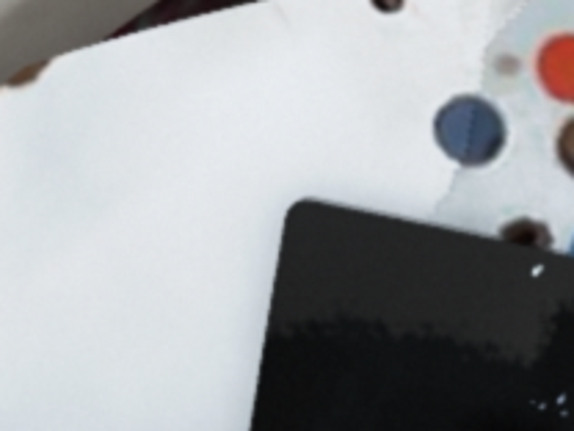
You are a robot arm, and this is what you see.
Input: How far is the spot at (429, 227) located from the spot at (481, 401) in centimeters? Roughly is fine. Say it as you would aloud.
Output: Four centimetres.
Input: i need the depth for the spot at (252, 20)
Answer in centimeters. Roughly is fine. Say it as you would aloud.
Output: Thirteen centimetres.
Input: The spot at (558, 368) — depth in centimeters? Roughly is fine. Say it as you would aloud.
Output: Thirteen centimetres.
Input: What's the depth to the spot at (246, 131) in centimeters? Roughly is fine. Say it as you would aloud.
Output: Thirteen centimetres.
